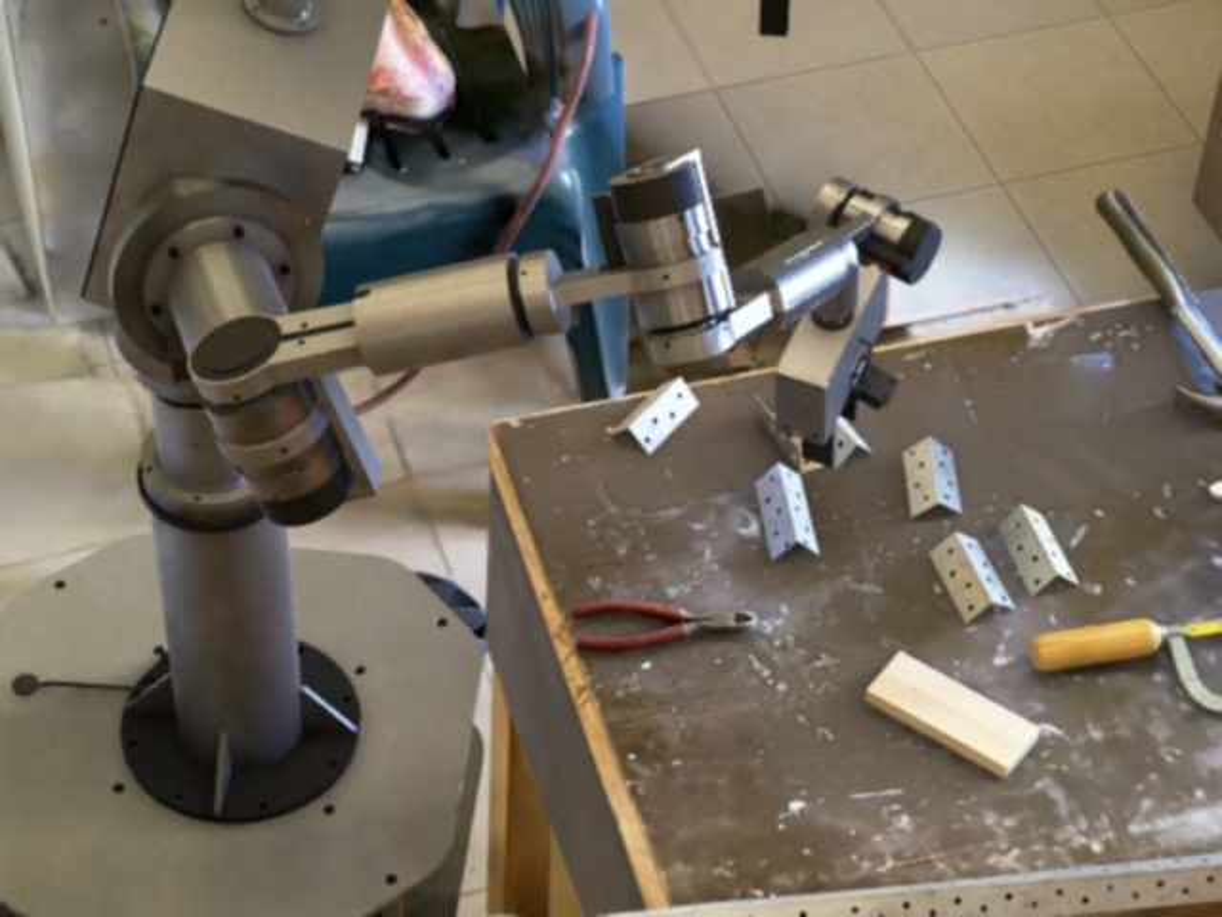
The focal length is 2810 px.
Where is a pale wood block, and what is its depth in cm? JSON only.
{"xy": [967, 736], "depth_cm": 225.8}
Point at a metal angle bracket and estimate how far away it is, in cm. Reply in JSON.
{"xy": [665, 400], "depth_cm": 251.7}
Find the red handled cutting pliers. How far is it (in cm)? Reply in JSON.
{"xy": [669, 635], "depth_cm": 233.0}
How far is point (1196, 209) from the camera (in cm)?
407.1
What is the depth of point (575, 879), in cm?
250.3
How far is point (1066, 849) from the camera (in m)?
2.201
